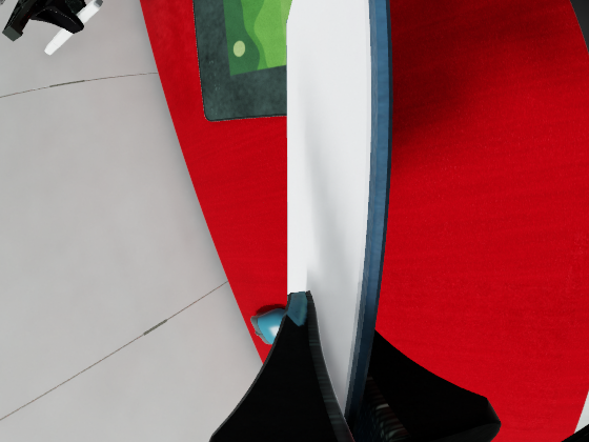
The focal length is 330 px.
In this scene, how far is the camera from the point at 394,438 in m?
0.04

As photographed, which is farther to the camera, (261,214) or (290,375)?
(261,214)

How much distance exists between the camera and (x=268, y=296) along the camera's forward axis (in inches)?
21.11

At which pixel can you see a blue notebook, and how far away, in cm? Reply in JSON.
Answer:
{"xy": [321, 141], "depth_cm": 7.9}

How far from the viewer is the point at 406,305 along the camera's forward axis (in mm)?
387

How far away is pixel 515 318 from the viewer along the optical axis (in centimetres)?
30.4

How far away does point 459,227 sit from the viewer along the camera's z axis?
0.32 m

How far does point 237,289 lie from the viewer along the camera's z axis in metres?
0.58

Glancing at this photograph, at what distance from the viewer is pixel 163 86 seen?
0.52m

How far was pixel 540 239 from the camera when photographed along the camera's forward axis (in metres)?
0.27

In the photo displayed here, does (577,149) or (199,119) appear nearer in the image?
(577,149)

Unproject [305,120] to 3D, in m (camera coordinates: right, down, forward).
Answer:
(0.004, -0.034, 0.107)

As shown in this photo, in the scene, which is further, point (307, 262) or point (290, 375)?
point (307, 262)

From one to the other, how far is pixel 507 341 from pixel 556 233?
14.6cm

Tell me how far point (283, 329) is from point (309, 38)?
0.09 meters

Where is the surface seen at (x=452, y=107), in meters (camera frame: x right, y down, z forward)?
(0.155, -0.109, 0.280)

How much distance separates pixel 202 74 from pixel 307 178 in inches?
16.74

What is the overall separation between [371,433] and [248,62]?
0.43 meters
